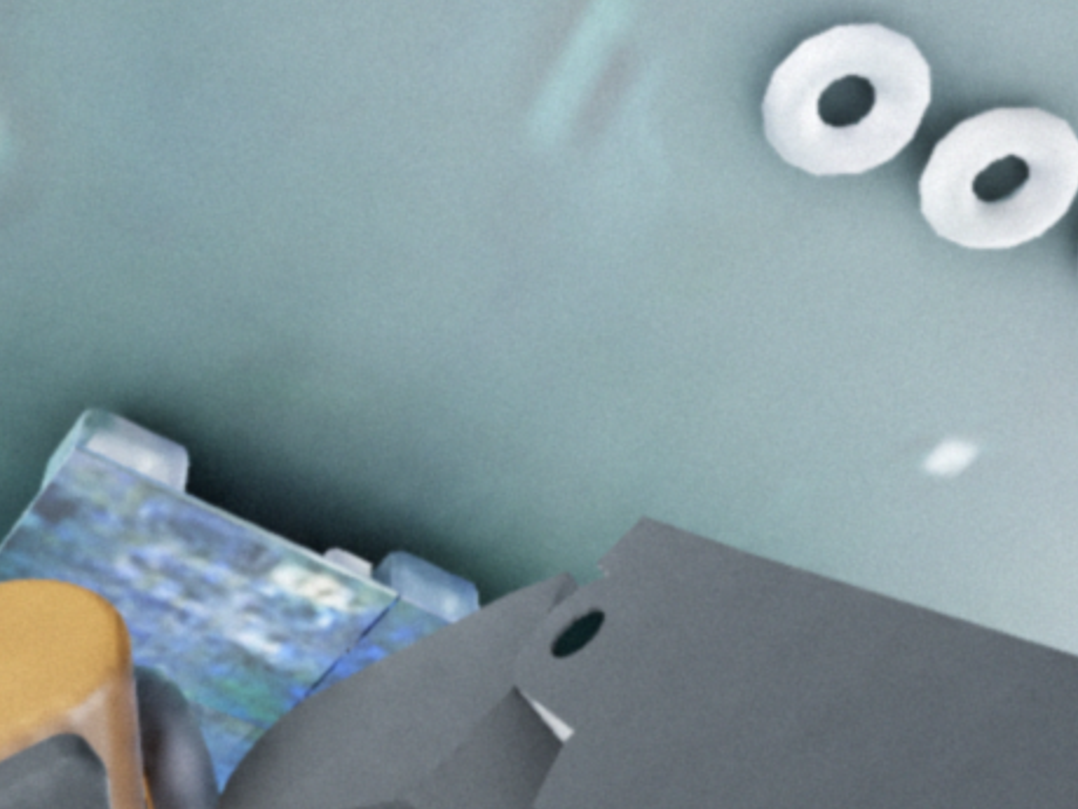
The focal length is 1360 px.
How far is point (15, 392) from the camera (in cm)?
15.3
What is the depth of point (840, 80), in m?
0.137
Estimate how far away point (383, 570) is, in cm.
16.3
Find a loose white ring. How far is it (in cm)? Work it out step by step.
Pixel: (854, 144)
Opposite edges: (761, 105), (929, 94)
Size in pixels = √((929 − 761)² + (105 − 94)²) = 168 px
True size ≈ 1.6 cm
Depth = focal length × true size ÷ size in pixels = 1360 × 1.6 ÷ 168 = 13.0 cm
